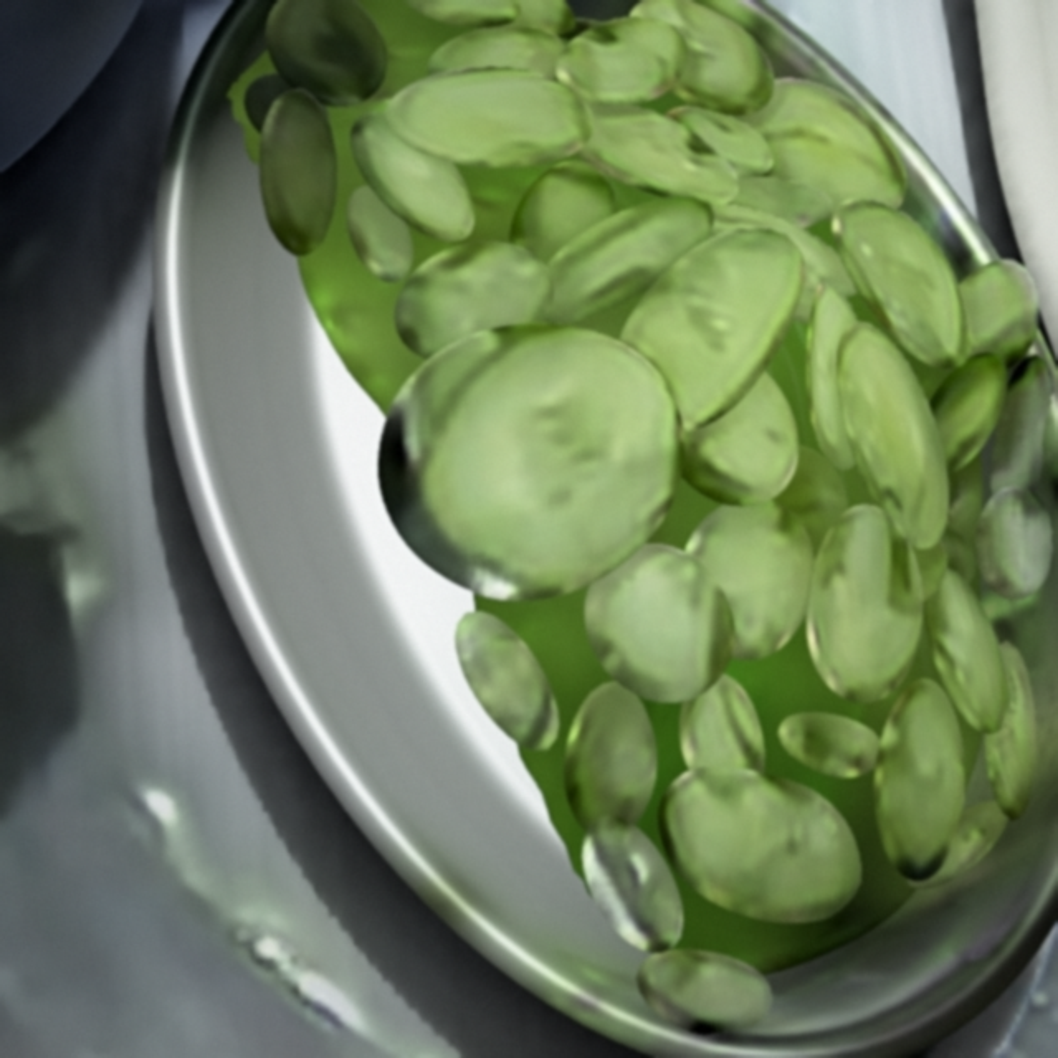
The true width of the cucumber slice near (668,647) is 2 cm.
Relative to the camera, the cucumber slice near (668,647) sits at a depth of 36 cm.
